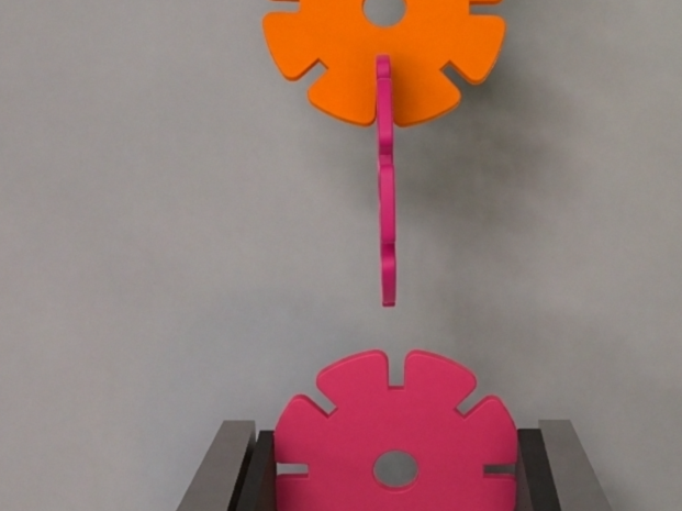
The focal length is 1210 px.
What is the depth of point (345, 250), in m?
0.205
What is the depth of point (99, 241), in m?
0.217
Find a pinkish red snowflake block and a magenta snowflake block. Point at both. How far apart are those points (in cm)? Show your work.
Pinkish red snowflake block: at (410, 407), depth ≈ 15.2 cm
Magenta snowflake block: at (387, 166), depth ≈ 14.3 cm
Gap in the image plane ≈ 2.9 cm
Depth gap = 15.2 − 14.3 = 0.9 cm
Straight-line distance = √(gap in the image plane² + depth gap²) = √(2.9² + 0.9²) = 3.0 cm
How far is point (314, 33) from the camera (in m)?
0.159
